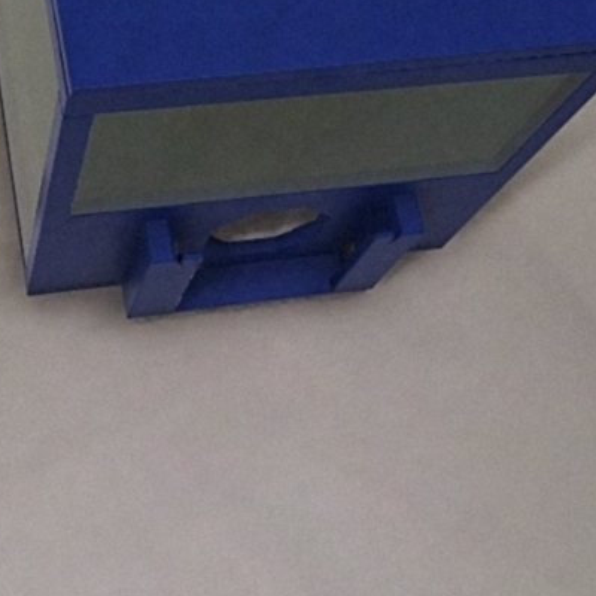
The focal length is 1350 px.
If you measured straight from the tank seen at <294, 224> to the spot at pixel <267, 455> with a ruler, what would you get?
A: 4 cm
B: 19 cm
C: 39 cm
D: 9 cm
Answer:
A
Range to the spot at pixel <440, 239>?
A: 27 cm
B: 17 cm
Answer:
A
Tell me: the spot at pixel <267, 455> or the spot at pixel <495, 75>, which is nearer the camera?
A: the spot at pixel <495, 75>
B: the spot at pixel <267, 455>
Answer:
A
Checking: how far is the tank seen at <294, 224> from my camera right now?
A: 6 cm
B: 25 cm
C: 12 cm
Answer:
B
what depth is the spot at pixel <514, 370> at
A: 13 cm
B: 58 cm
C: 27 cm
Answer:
C
